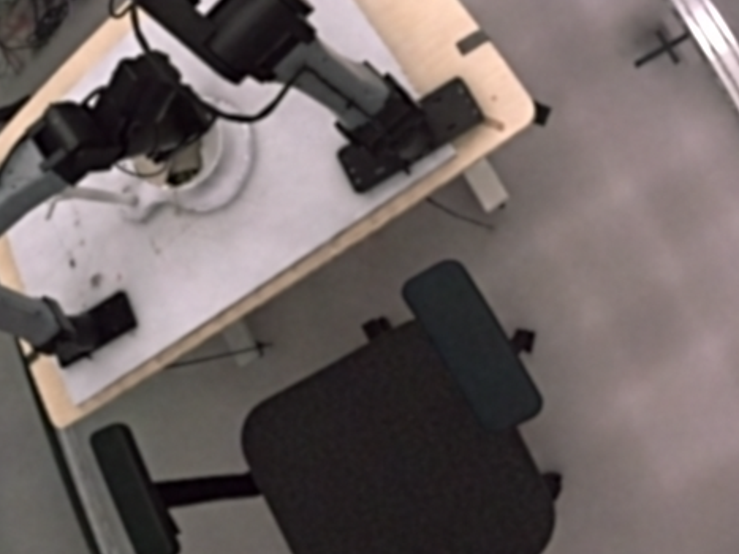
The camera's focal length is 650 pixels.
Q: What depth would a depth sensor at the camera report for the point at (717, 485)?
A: 1267 mm.
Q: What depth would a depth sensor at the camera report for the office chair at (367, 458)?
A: 1078 mm.
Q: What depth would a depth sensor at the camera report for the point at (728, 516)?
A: 1255 mm.
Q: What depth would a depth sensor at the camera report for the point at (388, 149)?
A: 776 mm.
